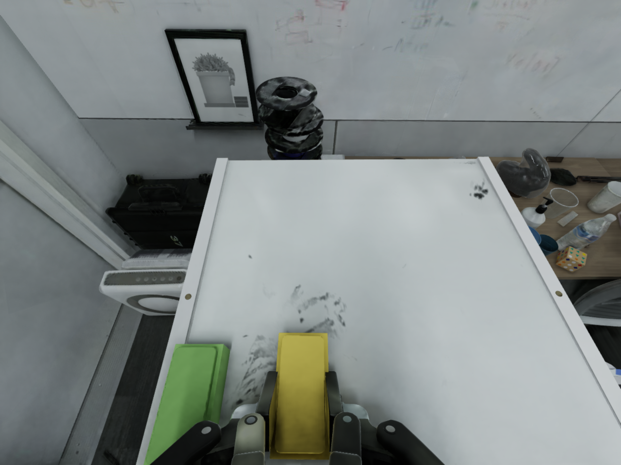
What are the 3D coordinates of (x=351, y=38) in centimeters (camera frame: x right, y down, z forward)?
(13.7, -65.0, 91.6)

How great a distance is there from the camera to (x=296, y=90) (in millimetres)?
899

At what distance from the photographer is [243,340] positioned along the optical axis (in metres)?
0.202

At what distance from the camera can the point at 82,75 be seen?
101.6cm

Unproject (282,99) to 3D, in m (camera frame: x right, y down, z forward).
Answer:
(-0.089, -0.421, 0.864)

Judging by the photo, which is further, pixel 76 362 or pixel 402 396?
pixel 76 362

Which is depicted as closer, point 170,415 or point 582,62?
point 170,415

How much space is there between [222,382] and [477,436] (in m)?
0.164

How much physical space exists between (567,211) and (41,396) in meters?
2.316

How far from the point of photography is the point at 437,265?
0.782ft

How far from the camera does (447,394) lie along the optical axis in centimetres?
18.3

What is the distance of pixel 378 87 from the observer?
1.053 m

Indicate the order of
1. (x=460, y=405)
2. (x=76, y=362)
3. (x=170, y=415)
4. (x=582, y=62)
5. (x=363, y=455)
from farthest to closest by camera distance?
1. (x=76, y=362)
2. (x=582, y=62)
3. (x=460, y=405)
4. (x=170, y=415)
5. (x=363, y=455)

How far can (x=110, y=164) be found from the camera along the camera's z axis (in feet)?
4.447

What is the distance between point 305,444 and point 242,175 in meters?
0.244

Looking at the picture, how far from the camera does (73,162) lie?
1.143 meters

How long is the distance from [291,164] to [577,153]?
167.1 cm
